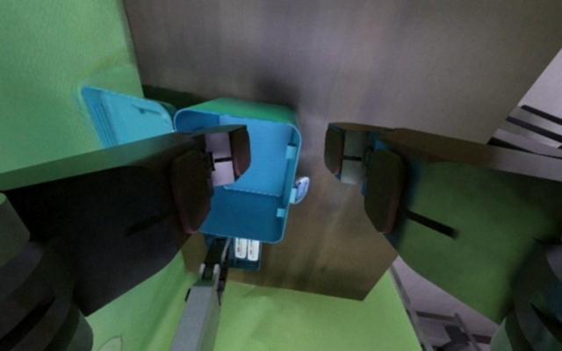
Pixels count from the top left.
I'd like to know which is nearer the camera: pixel x=336, y=127 or the white thermometer @ x=239, y=246.
=> pixel x=336, y=127
What distance separates pixel x=335, y=50 from the camera? Use m.
=> 0.279
Please verify whether the lens is less than 0.1 m from pixel x=335, y=113. Yes or no?
=> no
Which one is deeper in the image, pixel x=77, y=272 or pixel x=450, y=84?
=> pixel x=450, y=84
In this picture, how far from the camera is pixel x=286, y=132? Use m.
=> 0.351
What's the distance between pixel x=335, y=113 and the white thermometer @ x=239, y=246? Use m.
=> 0.426
how far away is pixel x=317, y=138 from the camera in this shot
Use m.
=> 0.354
